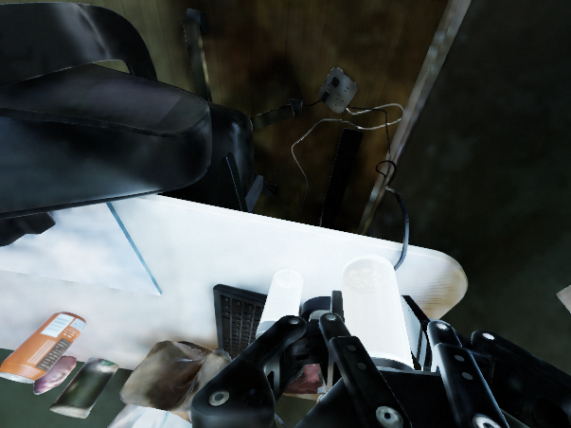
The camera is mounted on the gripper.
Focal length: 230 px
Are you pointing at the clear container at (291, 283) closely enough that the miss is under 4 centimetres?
No.
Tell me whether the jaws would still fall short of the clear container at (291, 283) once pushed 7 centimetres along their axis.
Yes.
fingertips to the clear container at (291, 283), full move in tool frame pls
7.7 centimetres left, 3.2 centimetres down, 11.9 centimetres forward.
